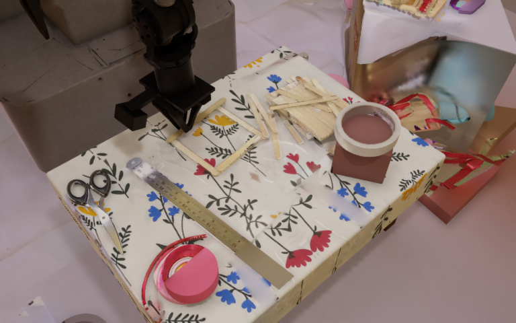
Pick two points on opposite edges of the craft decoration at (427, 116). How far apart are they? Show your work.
True size ≈ 8.1 cm
Opposite edges: (426, 94), (428, 130)
Size in the image = √((428 − 426)² + (130 − 94)²) = 36 px
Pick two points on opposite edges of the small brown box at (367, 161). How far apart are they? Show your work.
True size ≈ 8.2 cm
Opposite edges: (333, 155), (388, 166)
Size in the image = √((388 − 333)² + (166 − 155)²) = 56 px
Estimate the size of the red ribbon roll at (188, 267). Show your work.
True size ≈ 7.5 cm
Opposite edges: (181, 246), (200, 301)
Size in the image = √((200 − 181)² + (301 − 246)²) = 58 px
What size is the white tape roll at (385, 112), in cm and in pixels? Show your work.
True size ≈ 9.2 cm
Opposite edges: (336, 123), (398, 135)
Size in the image = √((398 − 336)² + (135 − 123)²) = 63 px
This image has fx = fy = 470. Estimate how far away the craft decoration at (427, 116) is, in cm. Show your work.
Depth = focal length × true size ÷ size in the image = 470 × 8.1 ÷ 36 = 105.8 cm
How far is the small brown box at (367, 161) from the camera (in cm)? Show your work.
Depth = focal length × true size ÷ size in the image = 470 × 8.2 ÷ 56 = 68.8 cm
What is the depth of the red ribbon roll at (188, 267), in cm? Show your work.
Depth = focal length × true size ÷ size in the image = 470 × 7.5 ÷ 58 = 60.8 cm
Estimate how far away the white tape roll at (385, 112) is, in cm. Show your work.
Depth = focal length × true size ÷ size in the image = 470 × 9.2 ÷ 63 = 68.6 cm
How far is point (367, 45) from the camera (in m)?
0.954
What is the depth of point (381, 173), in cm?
71.1
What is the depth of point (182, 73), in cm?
67.0
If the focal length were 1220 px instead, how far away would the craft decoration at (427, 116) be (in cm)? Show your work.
Depth = focal length × true size ÷ size in the image = 1220 × 8.1 ÷ 36 = 274.5 cm
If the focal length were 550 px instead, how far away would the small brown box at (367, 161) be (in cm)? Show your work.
Depth = focal length × true size ÷ size in the image = 550 × 8.2 ÷ 56 = 80.5 cm
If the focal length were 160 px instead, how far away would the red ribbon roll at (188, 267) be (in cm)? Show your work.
Depth = focal length × true size ÷ size in the image = 160 × 7.5 ÷ 58 = 20.7 cm
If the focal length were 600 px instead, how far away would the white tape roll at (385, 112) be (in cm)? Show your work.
Depth = focal length × true size ÷ size in the image = 600 × 9.2 ÷ 63 = 87.6 cm
